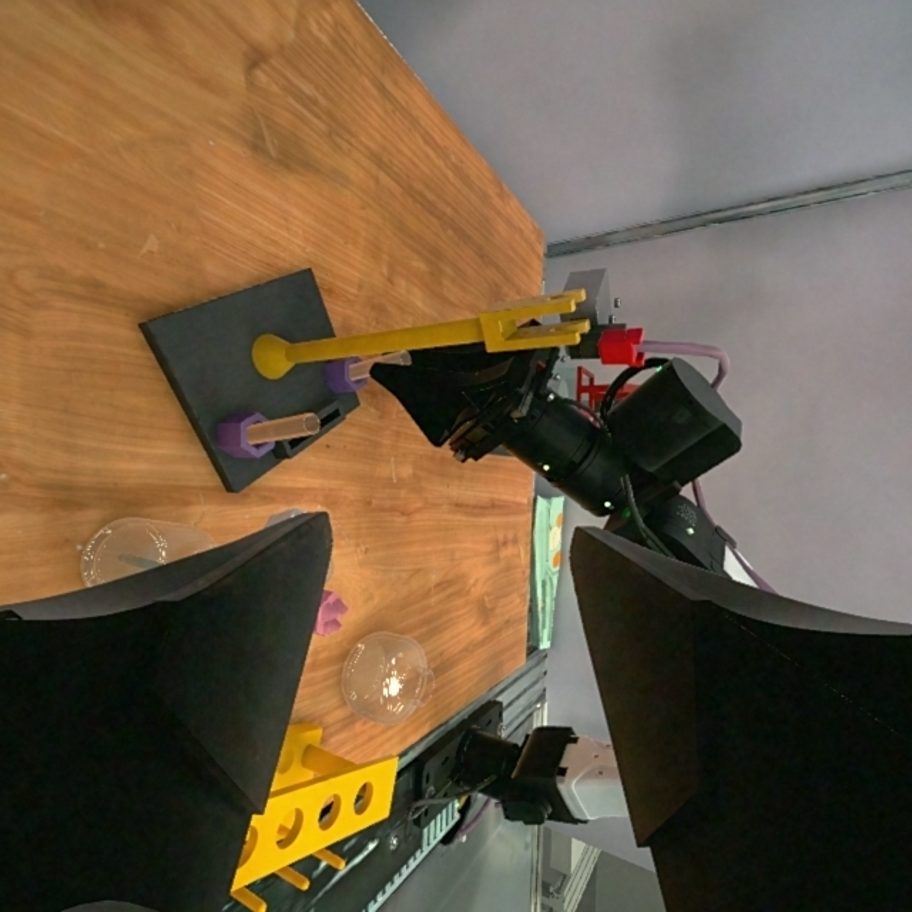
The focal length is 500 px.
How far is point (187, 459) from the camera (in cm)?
32.3
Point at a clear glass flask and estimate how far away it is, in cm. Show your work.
Pixel: (388, 691)
Edges: (367, 635), (403, 721)
Span in pixels = √((403 − 367)² + (721 − 635)²) = 93 px
Actual span ≈ 7.9 cm
Distance = focal length × actual span / span in pixels = 500 × 7.9 / 93 = 42.5 cm
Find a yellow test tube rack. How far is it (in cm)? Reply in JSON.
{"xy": [301, 744], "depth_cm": 38.5}
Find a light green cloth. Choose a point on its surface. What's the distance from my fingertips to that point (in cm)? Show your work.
Where the fingertips would meet: at (452, 517), depth ≈ 12.3 cm
Light green cloth: at (543, 603), depth ≈ 86.0 cm
Ahead = object depth − fingertip depth = 86.0 − 12.3 = 73.7 cm
Right of the fingertips ≈ 15.2 cm
Down from the fingertips ≈ 23.9 cm
Distance = √(ahead² + right² + down²) = √(73.7² + 15.2² + 23.9²) = 79.0 cm
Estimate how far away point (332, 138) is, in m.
0.430
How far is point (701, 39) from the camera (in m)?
0.489
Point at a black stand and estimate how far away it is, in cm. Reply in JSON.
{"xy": [288, 372], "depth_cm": 37.7}
